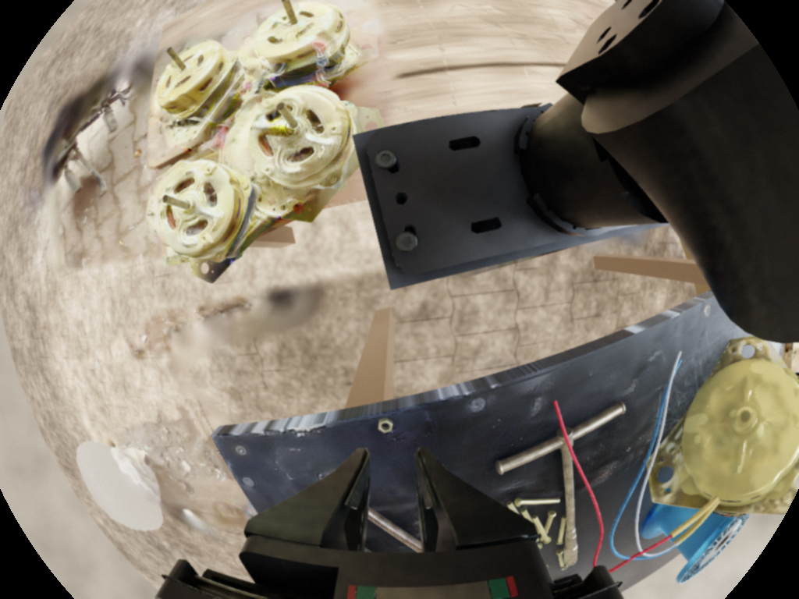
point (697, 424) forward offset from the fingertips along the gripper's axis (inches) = 0.4
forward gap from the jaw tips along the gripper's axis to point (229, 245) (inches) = 8.3
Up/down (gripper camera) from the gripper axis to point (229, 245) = up
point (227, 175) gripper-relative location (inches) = 7.4 to the left, then 7.3 up, then 7.3 forward
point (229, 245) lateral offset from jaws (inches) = 7.8 to the left
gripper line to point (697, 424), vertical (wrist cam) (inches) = 1.0 down
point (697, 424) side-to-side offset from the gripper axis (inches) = 9.5 to the right
